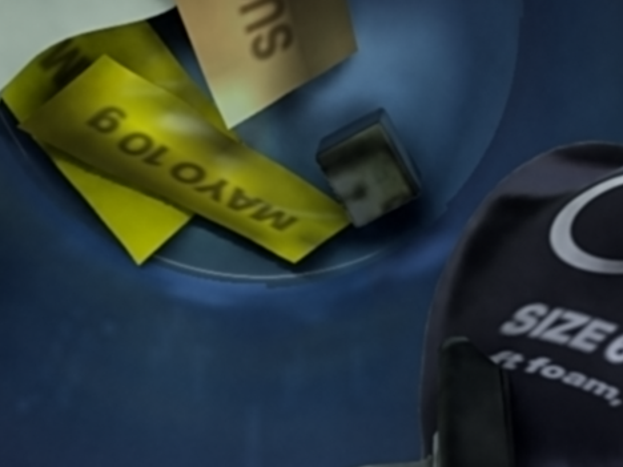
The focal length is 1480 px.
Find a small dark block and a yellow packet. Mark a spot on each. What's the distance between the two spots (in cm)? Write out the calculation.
Small dark block: at (365, 164), depth ~ 30.4 cm
Yellow packet: at (230, 177), depth ~ 31.1 cm
Difference in the image plane ~ 2.9 cm
Depth difference = 31.1 - 30.4 = 0.7 cm
Distance = sqrt(difference in the image plane**2 + depth difference**2) = sqrt(2.9**2 + 0.7**2) = 3.0 cm
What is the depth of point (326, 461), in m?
0.29
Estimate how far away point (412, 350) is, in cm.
30.2
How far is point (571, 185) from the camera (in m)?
0.17
